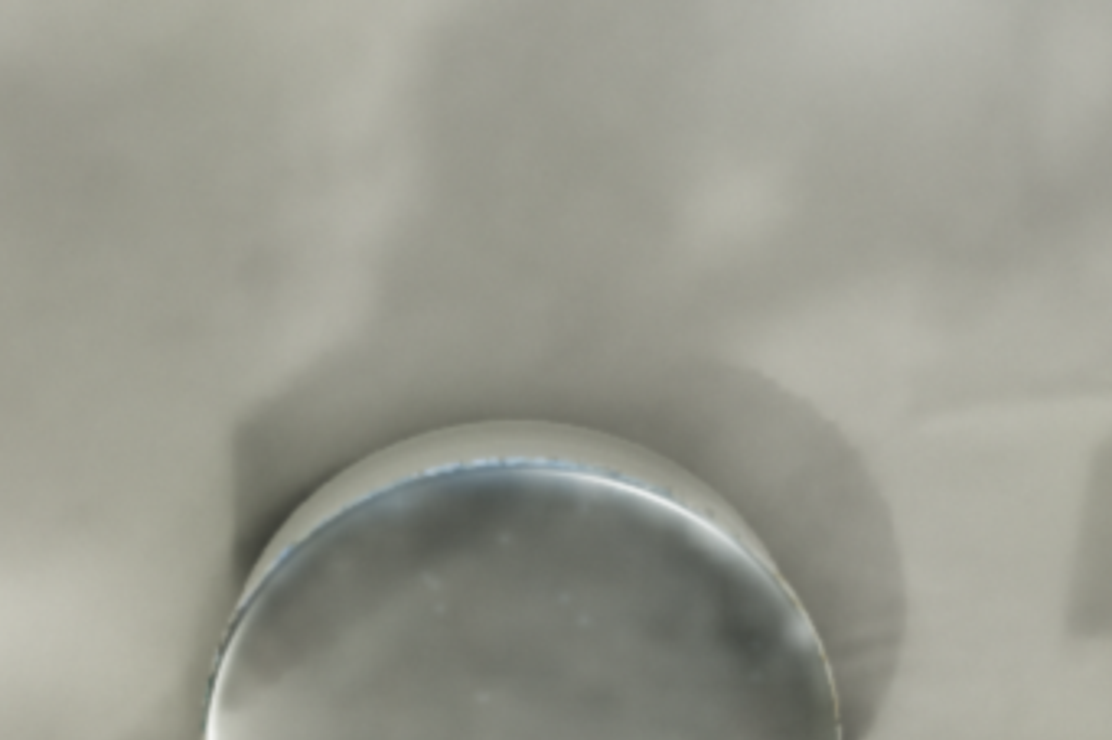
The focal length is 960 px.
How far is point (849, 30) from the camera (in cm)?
9.1
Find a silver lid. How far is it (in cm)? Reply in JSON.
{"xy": [490, 705], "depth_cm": 9.3}
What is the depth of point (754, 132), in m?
0.09
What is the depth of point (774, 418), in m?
0.10
